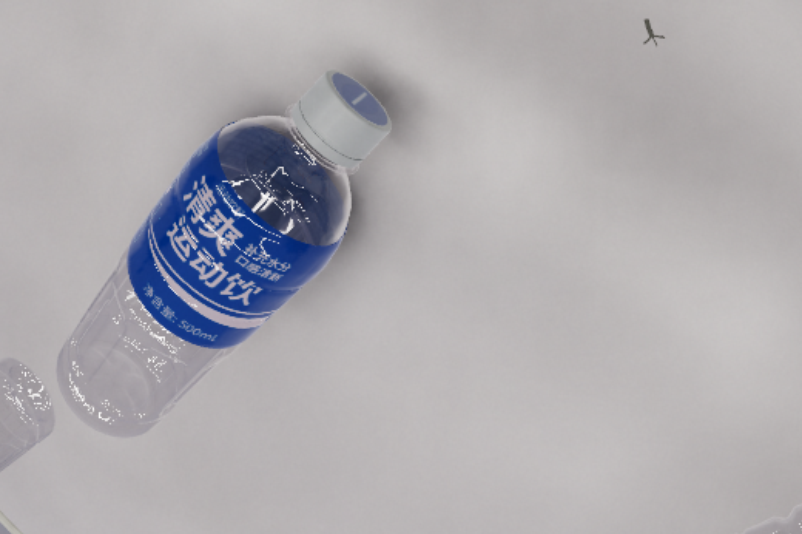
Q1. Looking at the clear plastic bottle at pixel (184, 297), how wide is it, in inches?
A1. It's about 2.4 in across.

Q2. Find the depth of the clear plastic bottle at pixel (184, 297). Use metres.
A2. Its depth is about 0.205 m.

